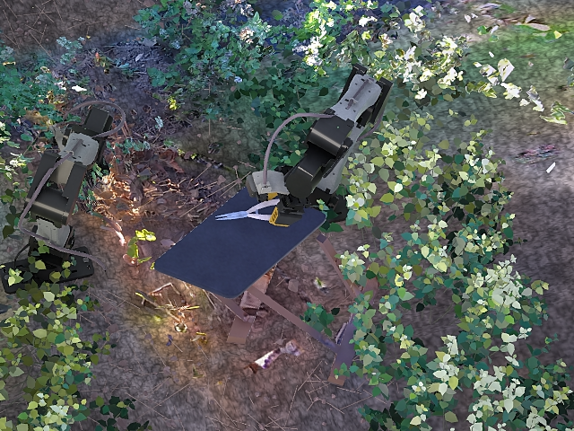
**From the camera, how far is the spot at 324,175?**
roughly 397cm

**Please compute the straight-line distance between the spot at 334,263 and the spot at 202,225.**
roughly 31cm

**Depth reading at the spot at 308,224?**
roughly 418cm

**Check whether the distance from the camera to the spot at 321,212 exceeds 950cm. Return a boolean.**
false

**what is distance of the spot at 337,197 to the camera**
roughly 437cm

**What's the camera depth reading for the spot at 179,272?**
roughly 407cm

